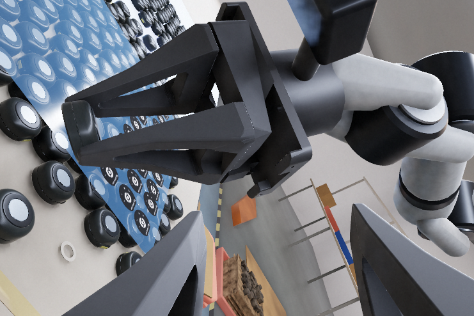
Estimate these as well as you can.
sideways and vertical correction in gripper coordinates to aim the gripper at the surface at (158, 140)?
Left: 5.3 cm; down: 1.4 cm.
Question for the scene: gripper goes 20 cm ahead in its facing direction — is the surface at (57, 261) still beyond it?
No.
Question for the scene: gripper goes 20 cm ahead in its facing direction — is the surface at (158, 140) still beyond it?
No.
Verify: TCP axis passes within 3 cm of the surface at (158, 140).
No.
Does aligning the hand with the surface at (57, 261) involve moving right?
No.
